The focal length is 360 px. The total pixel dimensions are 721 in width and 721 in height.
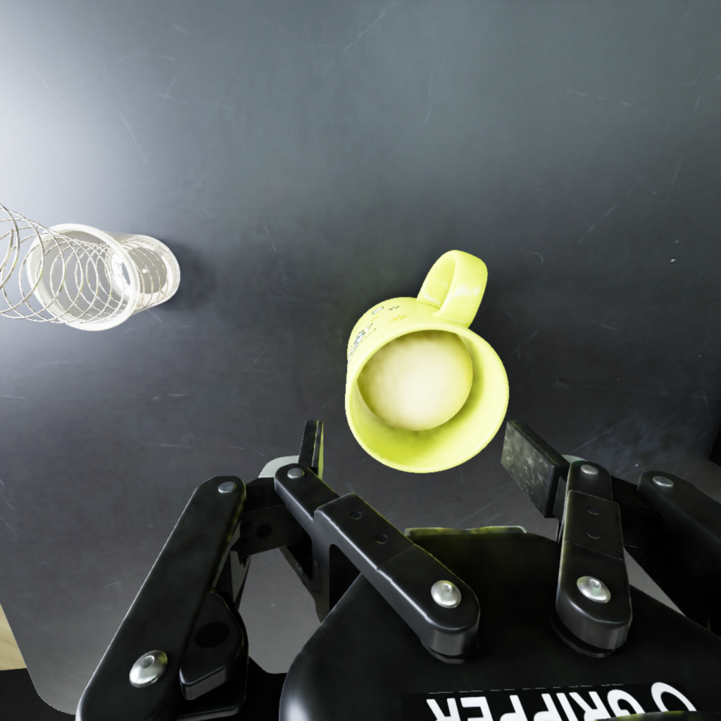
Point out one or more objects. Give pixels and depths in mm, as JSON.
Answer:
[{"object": "clear cylindrical container", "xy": [122, 265], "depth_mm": 253}]

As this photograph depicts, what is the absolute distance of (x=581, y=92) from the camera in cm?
23.3

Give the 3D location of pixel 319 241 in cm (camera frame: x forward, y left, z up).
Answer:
(25.6, 2.9, 8.3)

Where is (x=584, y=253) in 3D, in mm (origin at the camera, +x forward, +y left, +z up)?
(264, -162, 78)

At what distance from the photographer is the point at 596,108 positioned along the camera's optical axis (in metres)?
0.24

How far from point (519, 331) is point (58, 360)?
1.155 feet

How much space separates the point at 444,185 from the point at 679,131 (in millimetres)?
157

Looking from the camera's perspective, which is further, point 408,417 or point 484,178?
point 484,178

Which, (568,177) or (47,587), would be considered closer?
(568,177)

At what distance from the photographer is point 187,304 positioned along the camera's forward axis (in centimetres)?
26.6

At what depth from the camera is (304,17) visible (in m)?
0.22

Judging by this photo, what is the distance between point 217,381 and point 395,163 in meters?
0.20

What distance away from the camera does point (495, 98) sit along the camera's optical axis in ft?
0.76

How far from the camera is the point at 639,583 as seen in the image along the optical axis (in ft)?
1.20

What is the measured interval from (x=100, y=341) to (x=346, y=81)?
0.25 metres

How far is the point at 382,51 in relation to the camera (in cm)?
22.3

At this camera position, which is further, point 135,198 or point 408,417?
point 135,198

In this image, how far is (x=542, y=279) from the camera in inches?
10.57
